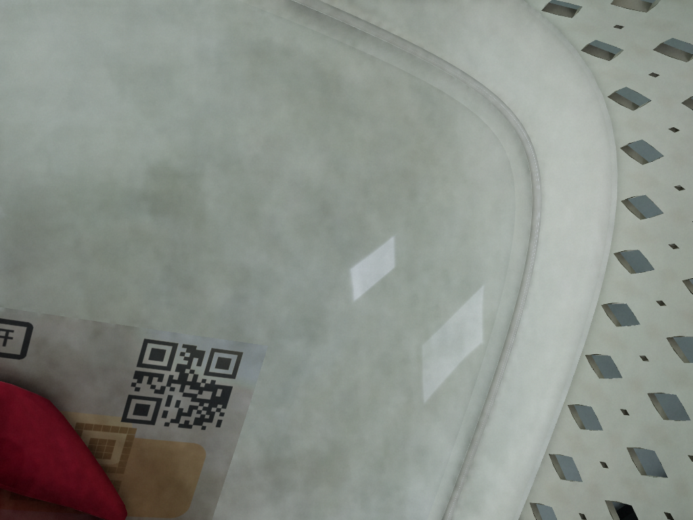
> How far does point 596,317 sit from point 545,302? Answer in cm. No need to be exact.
1 cm.
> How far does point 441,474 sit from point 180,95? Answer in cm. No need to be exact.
10 cm.
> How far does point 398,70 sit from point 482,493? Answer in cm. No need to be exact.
10 cm.
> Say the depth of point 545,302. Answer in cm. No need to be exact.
17 cm.
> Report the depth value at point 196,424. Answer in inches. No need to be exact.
6 in.
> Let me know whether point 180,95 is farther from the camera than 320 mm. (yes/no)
No.
